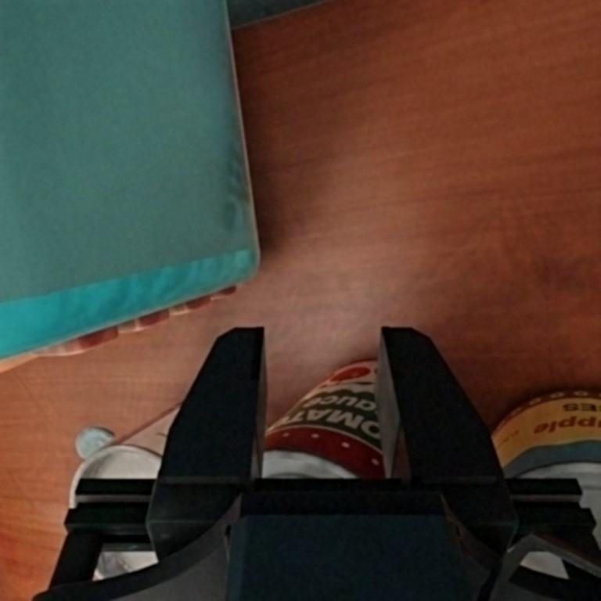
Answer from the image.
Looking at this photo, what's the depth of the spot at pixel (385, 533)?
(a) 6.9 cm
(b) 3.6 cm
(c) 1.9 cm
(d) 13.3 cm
a
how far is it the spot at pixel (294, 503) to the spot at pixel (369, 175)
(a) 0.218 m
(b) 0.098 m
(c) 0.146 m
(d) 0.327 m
c
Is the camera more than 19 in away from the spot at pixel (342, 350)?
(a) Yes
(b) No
b
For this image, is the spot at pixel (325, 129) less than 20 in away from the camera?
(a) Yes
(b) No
a
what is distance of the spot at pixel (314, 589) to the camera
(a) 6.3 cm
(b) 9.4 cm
a
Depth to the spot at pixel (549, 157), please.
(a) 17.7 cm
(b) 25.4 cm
a
